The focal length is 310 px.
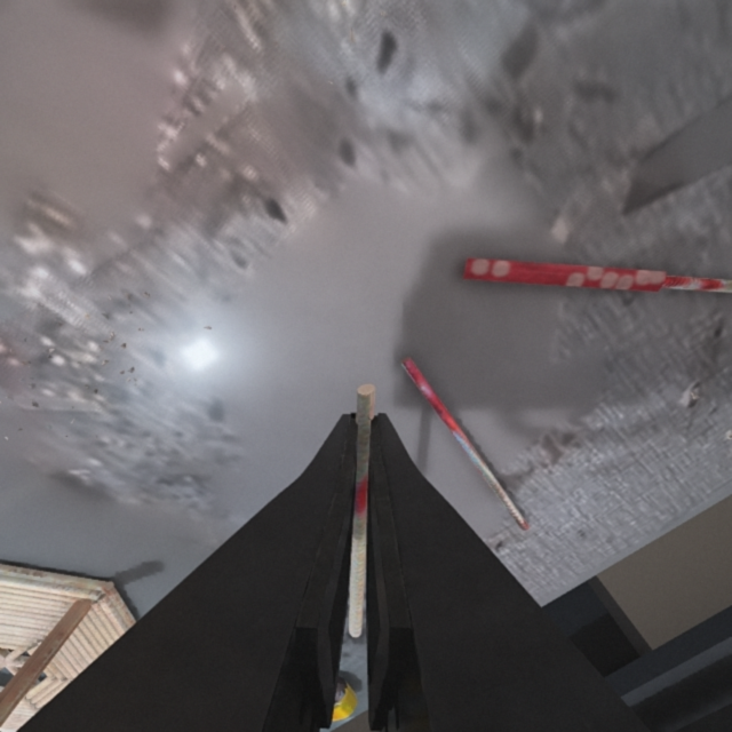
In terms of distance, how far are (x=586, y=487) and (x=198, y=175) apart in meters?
0.239

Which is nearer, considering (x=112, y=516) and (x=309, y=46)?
(x=309, y=46)

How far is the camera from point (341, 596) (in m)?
0.073

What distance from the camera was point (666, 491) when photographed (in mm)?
176

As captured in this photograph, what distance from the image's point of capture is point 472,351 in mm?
141

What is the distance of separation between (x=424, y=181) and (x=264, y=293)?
7.7 centimetres

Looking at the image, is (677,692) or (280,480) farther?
(677,692)

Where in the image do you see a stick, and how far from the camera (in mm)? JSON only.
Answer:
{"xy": [523, 524], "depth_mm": 173}

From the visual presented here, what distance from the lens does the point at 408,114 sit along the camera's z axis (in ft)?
0.359

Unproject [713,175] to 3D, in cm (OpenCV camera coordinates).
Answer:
(13.6, -7.5, 12.0)

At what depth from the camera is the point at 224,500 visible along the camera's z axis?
165 mm

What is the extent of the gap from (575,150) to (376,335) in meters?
0.103

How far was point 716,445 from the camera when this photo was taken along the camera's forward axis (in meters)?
0.166

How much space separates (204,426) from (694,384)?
24.3 cm

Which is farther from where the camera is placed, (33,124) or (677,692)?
(677,692)

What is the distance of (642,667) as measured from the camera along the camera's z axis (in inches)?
8.83

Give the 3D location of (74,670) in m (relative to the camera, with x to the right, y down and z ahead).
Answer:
(-0.186, 0.195, 0.196)

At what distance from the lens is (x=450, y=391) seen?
148 mm
